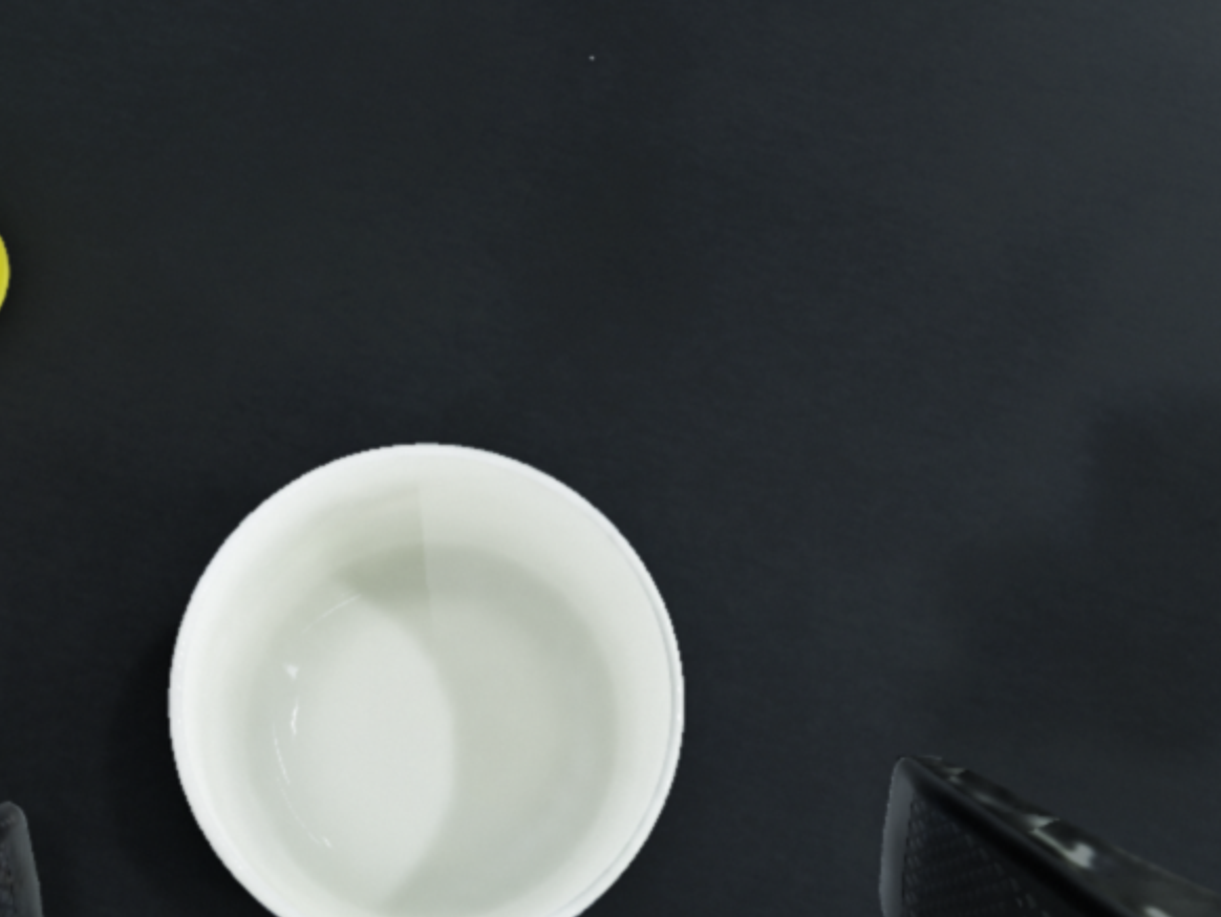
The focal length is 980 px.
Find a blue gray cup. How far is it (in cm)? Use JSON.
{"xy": [418, 645], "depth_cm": 23.6}
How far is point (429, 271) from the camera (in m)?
0.270
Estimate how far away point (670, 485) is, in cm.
25.6
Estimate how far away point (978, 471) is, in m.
0.261
